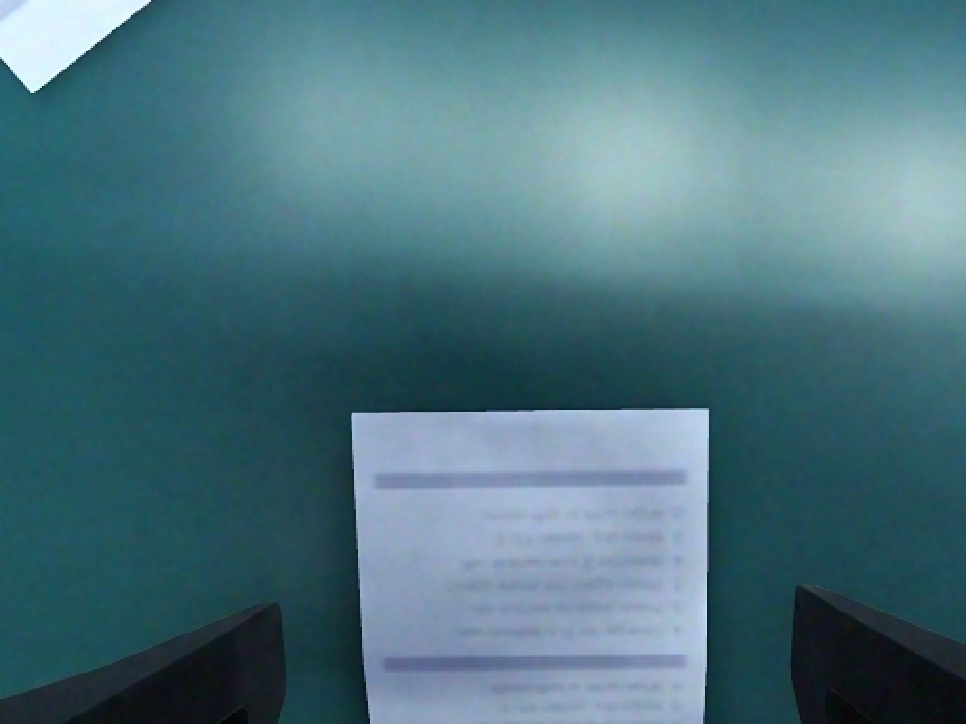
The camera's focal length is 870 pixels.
In this picture, point (431, 63) is left of the gripper or right?
Left.
What distance lies between point (904, 44) and the tips of the gripper in mm?
100mm.
Does the TCP fall short of point (431, 63) after 40mm along its heading?
Nope.
For the hand to aim right at point (431, 63), up or down according to its camera?
Up.
